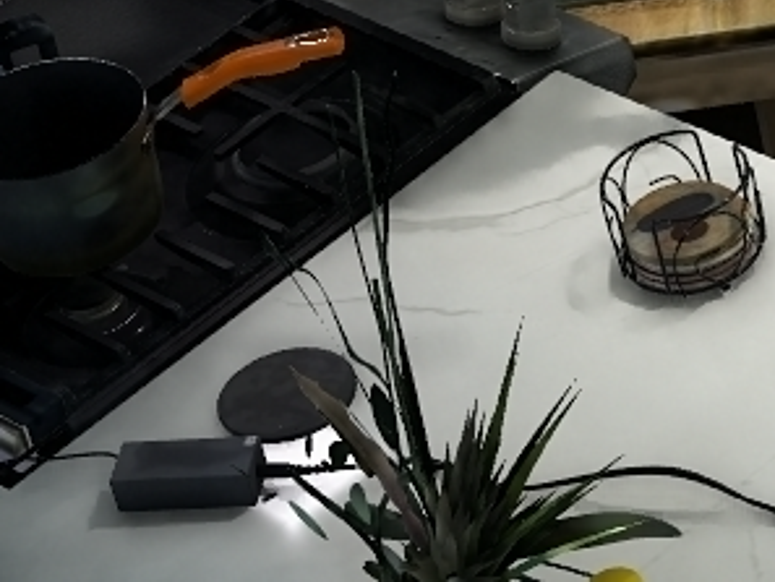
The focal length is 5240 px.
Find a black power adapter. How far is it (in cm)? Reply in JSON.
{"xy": [155, 486], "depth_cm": 402.6}
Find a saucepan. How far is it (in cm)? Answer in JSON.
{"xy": [66, 129], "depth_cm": 434.5}
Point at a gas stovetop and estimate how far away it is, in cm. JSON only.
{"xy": [165, 309], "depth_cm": 420.1}
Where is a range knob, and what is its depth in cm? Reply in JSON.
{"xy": [531, 19], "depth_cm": 445.6}
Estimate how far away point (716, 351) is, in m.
4.083
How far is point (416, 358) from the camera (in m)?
4.140
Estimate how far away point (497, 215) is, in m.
4.275
